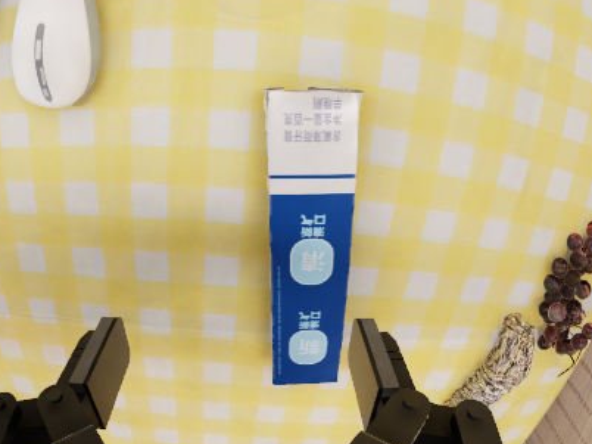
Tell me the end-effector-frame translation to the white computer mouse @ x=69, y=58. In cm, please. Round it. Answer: left by 11 centimeters, then up by 11 centimeters, then forward by 12 centimeters
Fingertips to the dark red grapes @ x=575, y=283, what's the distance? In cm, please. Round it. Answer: 32 centimeters
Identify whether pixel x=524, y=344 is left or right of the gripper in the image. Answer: right
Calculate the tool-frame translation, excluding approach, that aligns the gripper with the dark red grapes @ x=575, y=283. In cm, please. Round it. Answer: right by 29 centimeters, then down by 5 centimeters
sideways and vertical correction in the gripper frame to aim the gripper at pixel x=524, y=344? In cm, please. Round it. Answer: right by 26 centimeters, then down by 12 centimeters
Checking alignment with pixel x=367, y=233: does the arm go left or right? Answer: right
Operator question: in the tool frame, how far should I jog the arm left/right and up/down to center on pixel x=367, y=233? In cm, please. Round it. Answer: right by 9 centimeters, then down by 3 centimeters
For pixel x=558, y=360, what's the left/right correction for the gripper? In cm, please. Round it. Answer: right by 36 centimeters
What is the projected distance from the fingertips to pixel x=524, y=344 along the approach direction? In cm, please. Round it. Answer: 12 centimeters
